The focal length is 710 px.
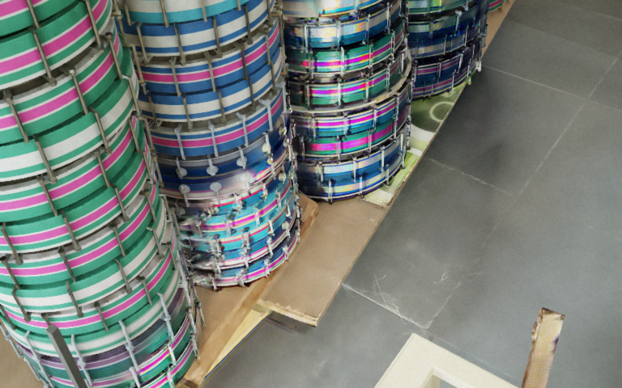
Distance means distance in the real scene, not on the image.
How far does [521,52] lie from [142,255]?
186.1 centimetres

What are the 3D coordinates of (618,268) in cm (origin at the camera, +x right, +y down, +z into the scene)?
(82.0, 20.0, 188.1)

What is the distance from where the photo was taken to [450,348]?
1.728 meters

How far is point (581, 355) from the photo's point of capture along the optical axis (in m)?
1.699

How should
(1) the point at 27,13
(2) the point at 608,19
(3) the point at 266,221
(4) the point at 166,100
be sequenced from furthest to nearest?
(2) the point at 608,19
(3) the point at 266,221
(4) the point at 166,100
(1) the point at 27,13

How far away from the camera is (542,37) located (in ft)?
8.823

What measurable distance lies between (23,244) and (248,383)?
763 mm

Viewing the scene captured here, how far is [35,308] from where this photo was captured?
1.198 meters

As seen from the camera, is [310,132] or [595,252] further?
[595,252]

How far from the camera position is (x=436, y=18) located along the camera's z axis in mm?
2094

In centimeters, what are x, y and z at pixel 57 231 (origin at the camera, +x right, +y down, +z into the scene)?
(-39.1, 5.8, 109.0)

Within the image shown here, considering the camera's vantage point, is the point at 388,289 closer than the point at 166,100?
No

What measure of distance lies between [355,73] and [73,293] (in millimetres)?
877

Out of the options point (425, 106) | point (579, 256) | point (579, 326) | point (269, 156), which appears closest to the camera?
point (269, 156)

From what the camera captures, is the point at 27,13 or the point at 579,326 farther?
the point at 579,326

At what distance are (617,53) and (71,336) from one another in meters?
2.183

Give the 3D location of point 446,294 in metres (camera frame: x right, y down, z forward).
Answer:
(0.355, 0.264, 1.846)

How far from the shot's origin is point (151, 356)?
140.0 cm

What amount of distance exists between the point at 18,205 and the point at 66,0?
12.66 inches

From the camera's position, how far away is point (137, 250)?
122.6cm

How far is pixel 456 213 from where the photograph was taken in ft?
6.730

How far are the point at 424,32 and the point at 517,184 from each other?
1.759 ft

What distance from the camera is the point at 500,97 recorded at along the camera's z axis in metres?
2.436
